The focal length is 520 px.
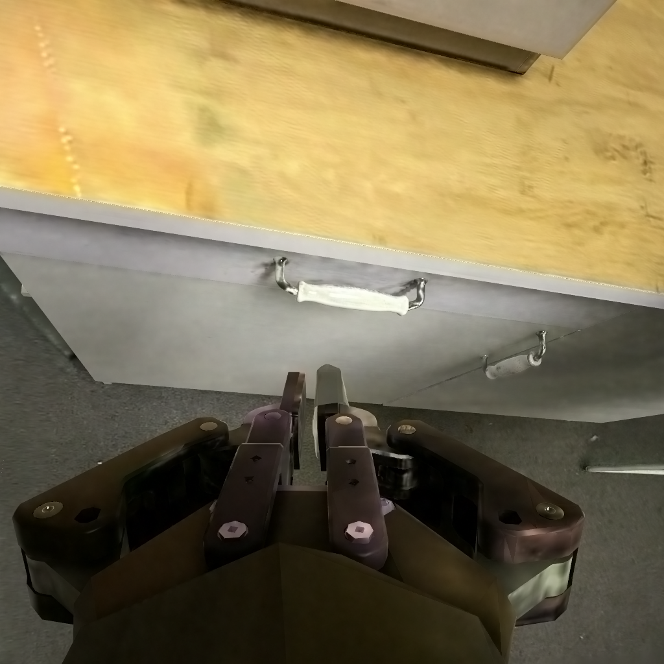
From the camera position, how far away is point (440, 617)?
0.237ft

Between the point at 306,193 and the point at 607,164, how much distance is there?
0.932 feet

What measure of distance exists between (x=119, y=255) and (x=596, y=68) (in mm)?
471

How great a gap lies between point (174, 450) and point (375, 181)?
29.3 centimetres

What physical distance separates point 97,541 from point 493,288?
0.438 m

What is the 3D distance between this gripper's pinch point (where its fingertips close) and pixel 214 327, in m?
0.460

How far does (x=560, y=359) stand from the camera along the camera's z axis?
0.742m

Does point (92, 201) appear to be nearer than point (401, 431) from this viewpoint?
No

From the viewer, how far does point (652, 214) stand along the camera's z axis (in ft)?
1.507

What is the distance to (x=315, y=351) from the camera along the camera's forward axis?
74.4 centimetres

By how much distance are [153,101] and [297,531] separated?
1.084 feet

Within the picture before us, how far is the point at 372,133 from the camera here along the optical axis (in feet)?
1.301

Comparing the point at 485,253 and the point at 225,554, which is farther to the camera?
the point at 485,253

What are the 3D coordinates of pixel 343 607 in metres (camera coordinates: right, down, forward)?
(0.002, 0.035, 0.065)

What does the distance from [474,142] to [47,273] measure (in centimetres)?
40.6

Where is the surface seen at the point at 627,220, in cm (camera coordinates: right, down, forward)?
(25.5, -9.6, 44.9)

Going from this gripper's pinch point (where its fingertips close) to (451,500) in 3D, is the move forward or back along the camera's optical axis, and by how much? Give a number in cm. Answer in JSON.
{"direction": "back", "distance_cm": 7.4}

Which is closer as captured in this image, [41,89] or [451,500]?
[451,500]

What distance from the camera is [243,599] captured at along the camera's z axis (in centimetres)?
6.4

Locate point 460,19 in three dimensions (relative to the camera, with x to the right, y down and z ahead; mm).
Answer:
(92, -226, 376)

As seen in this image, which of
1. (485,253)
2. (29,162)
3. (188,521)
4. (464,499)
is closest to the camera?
(188,521)

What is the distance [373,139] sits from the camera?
395 millimetres

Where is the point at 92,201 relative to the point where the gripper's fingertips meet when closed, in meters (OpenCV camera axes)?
(-0.141, -0.107, 0.109)

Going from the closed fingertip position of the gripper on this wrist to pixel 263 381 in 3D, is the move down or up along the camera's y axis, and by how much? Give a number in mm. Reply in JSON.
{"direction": "down", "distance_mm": 67}

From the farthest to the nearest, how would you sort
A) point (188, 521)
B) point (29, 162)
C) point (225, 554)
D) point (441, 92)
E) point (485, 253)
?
point (441, 92) > point (485, 253) > point (29, 162) > point (188, 521) > point (225, 554)

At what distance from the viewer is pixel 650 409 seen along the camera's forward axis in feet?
3.681

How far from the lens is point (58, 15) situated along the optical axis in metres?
0.349
